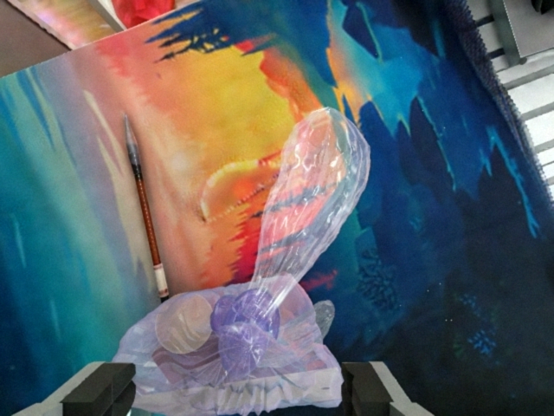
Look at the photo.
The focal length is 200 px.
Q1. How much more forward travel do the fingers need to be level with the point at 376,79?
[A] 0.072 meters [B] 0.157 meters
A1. [B] 0.157 meters

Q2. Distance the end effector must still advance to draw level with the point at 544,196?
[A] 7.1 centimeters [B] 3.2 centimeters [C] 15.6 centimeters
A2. [C] 15.6 centimeters

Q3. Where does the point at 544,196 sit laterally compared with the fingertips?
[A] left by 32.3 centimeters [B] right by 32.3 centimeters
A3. [B] right by 32.3 centimeters

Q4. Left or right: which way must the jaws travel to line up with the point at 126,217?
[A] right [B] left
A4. [B] left

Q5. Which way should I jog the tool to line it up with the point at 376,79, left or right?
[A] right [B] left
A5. [A] right

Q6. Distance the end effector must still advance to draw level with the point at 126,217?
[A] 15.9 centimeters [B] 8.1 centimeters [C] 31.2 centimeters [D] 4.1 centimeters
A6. [A] 15.9 centimeters

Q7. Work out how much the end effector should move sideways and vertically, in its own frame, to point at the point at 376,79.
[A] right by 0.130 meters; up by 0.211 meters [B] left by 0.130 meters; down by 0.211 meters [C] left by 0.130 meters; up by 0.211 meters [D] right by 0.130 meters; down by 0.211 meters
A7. [A] right by 0.130 meters; up by 0.211 meters

